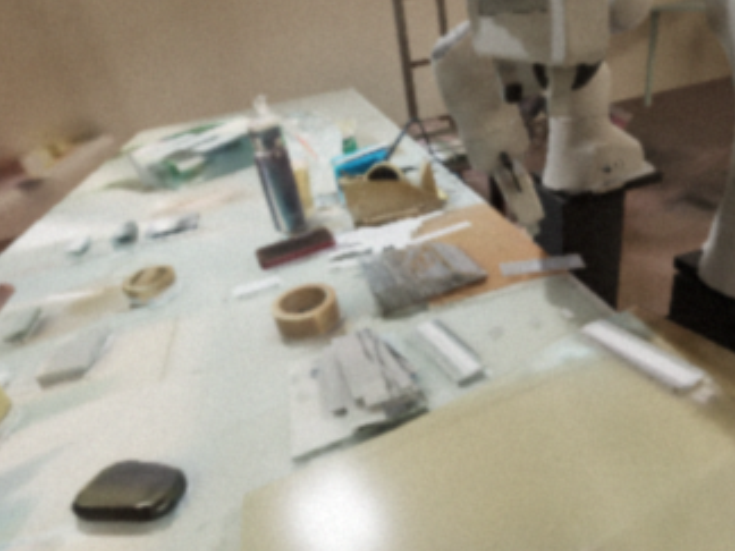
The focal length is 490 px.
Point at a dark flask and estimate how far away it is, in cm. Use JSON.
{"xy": [271, 164], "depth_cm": 101.8}
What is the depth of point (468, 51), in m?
0.61
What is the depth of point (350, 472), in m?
0.49
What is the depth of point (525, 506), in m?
0.43
